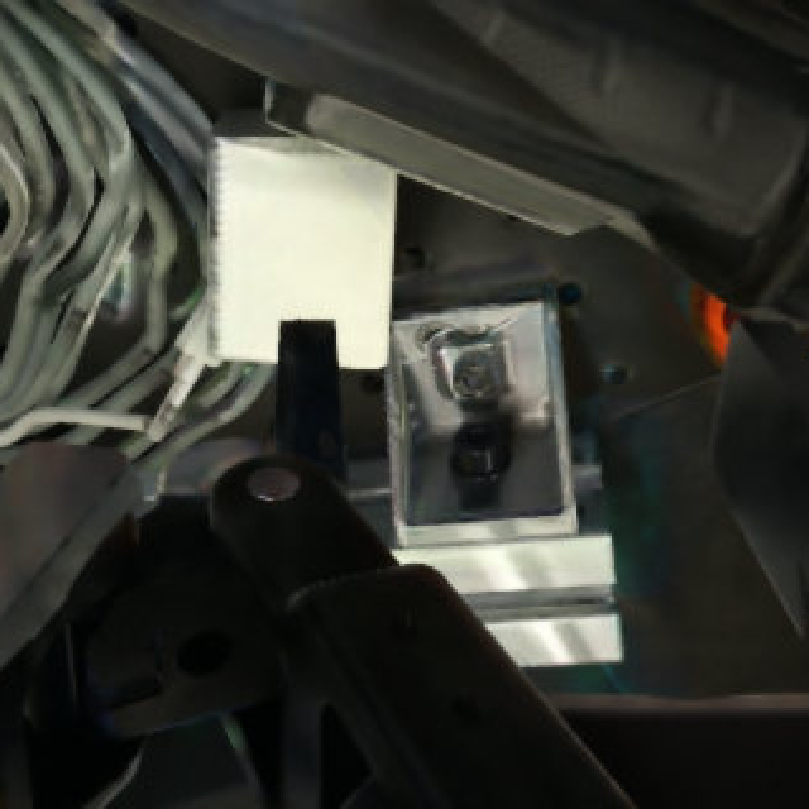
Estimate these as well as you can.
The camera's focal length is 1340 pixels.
**Which of the two, point (x=231, y=231) or point (x=425, y=420), is closer to the fingers of the gripper?
[1] point (x=425, y=420) [2] point (x=231, y=231)**
[2] point (x=231, y=231)

